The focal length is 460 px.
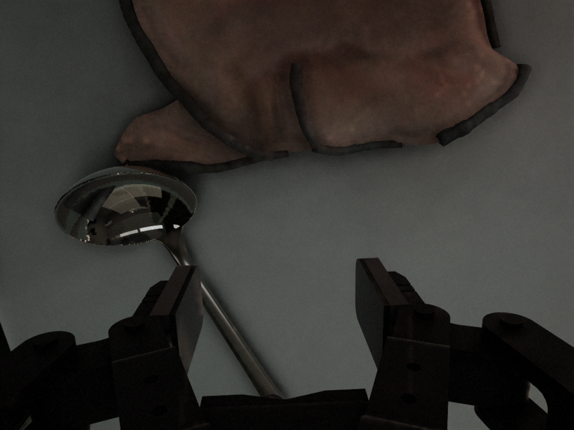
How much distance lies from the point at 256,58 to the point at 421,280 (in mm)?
170

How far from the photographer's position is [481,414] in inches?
4.29

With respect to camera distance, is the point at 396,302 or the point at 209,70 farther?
the point at 209,70

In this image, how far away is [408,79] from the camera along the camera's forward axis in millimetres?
239

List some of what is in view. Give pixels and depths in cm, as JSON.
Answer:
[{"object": "silver ladle", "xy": [139, 215], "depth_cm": 27.1}]

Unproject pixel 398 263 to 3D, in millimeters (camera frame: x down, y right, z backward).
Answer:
(31, 71, -288)

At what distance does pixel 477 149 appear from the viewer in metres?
0.270

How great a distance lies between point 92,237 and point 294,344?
142 mm

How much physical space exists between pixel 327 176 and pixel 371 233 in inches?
1.79

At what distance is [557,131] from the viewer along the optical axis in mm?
269

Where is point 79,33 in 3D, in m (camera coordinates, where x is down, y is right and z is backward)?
(-0.098, -0.112, -0.246)

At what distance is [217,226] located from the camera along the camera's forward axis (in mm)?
278

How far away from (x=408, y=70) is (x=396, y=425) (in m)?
0.209

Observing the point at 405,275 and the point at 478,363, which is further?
the point at 405,275

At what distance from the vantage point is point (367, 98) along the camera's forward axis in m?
0.240

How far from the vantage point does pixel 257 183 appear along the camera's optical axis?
10.69 inches

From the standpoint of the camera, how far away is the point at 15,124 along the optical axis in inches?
10.16
